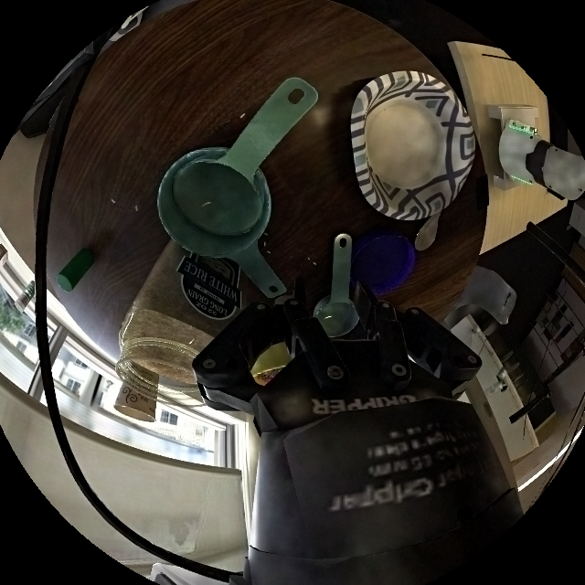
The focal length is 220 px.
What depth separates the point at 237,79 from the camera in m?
0.123

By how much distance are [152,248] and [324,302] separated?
0.226 meters

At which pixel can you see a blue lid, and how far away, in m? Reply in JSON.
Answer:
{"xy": [369, 250], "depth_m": 0.259}

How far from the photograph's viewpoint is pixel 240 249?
0.593ft

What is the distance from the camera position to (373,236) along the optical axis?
0.235 meters

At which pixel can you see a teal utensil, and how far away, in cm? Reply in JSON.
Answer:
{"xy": [332, 313], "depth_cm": 32.1}

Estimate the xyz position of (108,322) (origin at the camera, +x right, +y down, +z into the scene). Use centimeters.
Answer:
(-33.0, 5.3, 29.8)

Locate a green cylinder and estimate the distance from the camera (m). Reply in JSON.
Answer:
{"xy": [75, 274], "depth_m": 0.176}

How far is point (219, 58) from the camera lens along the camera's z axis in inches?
4.12

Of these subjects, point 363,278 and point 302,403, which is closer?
point 302,403

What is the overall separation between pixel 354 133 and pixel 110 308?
1.329 feet

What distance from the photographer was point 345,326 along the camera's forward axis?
310mm

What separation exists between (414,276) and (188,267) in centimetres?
29.9

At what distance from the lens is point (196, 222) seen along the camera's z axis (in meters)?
0.188

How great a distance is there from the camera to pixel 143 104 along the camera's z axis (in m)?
0.118

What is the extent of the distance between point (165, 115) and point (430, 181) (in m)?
0.278

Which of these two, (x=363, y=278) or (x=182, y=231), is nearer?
(x=182, y=231)

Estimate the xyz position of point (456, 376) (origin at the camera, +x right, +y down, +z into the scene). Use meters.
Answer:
(0.077, 0.039, 0.078)

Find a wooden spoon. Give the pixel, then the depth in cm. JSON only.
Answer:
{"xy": [429, 226], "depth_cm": 23.8}

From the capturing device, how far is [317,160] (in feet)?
0.605

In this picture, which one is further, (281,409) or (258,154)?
(258,154)

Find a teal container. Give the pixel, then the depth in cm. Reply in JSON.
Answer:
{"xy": [237, 247], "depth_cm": 18.7}
